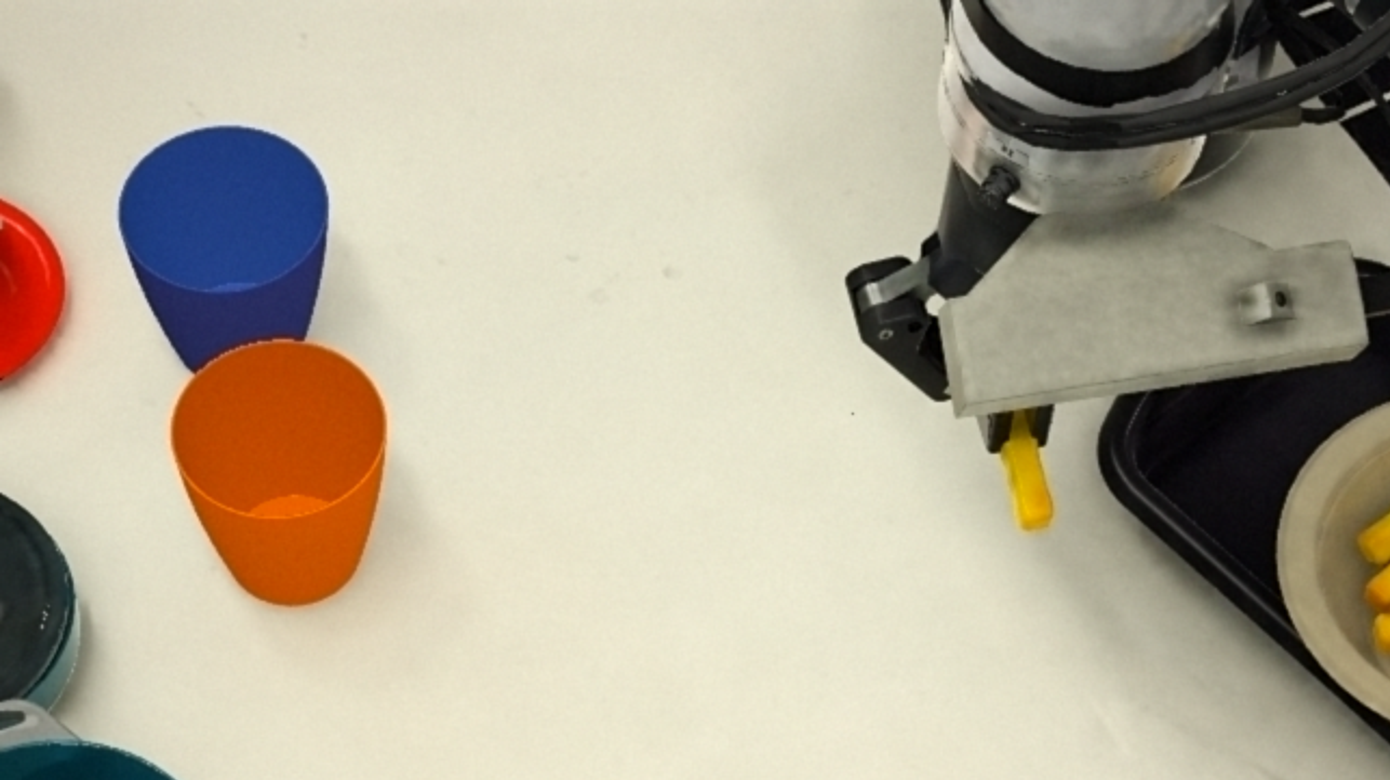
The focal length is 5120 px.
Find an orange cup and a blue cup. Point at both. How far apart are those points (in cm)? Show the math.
Orange cup: at (305, 426), depth ~ 189.0 cm
Blue cup: at (243, 240), depth ~ 195.3 cm
Offset in the image plane ~ 7.9 cm
Depth offset = 195.3 - 189.0 = 6.3 cm
Distance = sqrt(offset in the image plane**2 + depth offset**2) = sqrt(7.9**2 + 6.3**2) = 10.1 cm
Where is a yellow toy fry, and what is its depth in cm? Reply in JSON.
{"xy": [1021, 461], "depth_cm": 179.5}
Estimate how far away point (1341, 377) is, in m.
1.954
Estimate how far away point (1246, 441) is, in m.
1.936
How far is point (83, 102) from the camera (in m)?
2.016
